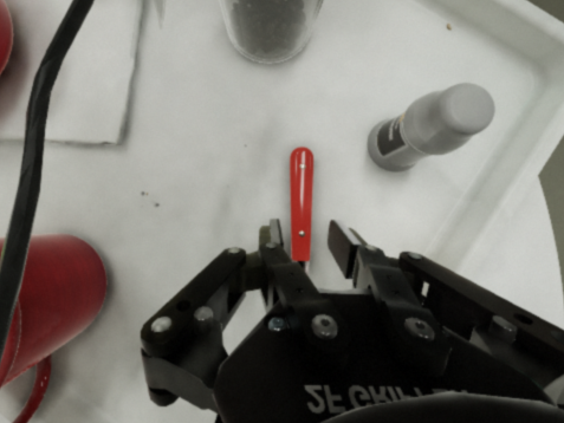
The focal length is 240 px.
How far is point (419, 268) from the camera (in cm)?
10.6
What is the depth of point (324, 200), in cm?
19.0
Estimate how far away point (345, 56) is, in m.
0.202
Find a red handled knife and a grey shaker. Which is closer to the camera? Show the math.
Red handled knife: pixel (303, 245), depth ≈ 17.6 cm
Grey shaker: pixel (436, 135), depth ≈ 13.4 cm
Depths: 13.4 < 17.6
Closer to the camera: grey shaker
